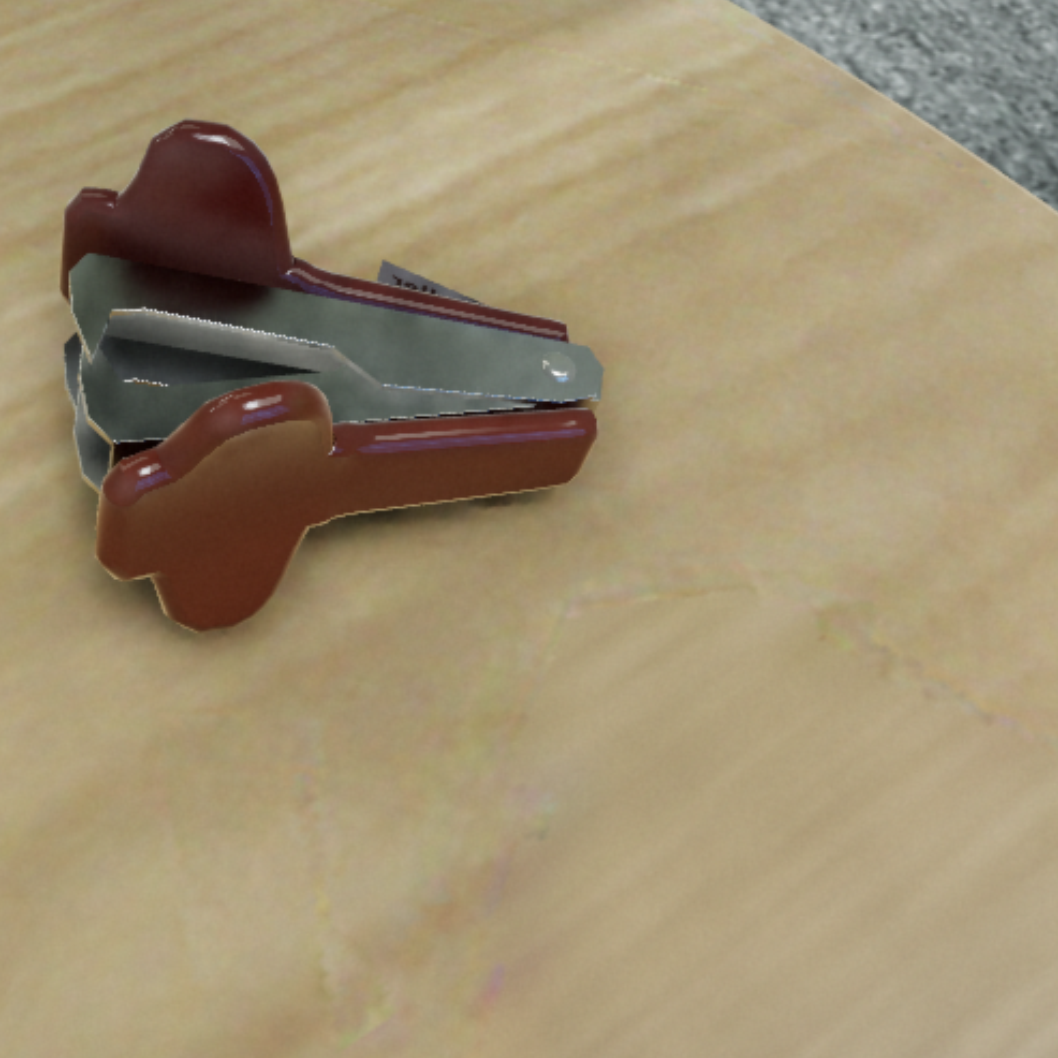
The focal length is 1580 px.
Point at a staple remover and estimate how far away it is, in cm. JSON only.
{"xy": [284, 428], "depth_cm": 13.8}
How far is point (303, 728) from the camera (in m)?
0.160
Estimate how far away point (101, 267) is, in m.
0.151
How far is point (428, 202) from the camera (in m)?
0.196
